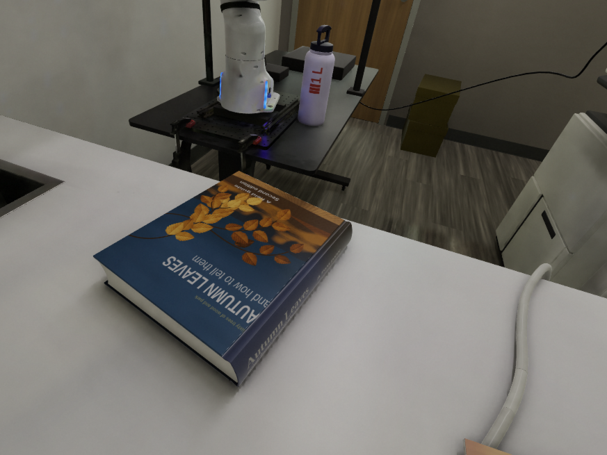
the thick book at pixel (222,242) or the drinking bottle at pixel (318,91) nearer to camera thick book
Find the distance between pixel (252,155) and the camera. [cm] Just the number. 86.3
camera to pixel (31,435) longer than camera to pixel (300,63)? Nope
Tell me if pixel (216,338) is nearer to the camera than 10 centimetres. Nope
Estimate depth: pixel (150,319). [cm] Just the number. 33.1
